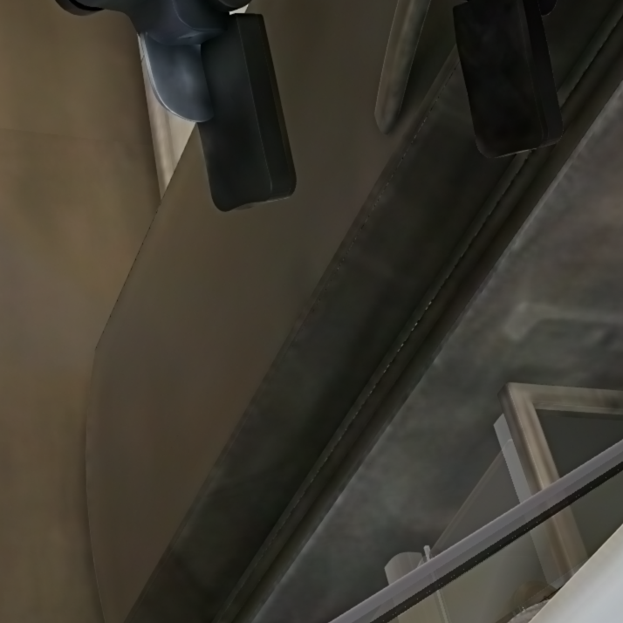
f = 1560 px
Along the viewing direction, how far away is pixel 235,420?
about 4.4 ft
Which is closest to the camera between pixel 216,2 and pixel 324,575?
pixel 216,2
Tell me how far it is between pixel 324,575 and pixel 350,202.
about 1.5 ft
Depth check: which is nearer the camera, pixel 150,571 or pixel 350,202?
pixel 350,202
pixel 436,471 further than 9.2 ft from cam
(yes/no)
no
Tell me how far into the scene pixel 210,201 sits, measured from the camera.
about 4.7 ft
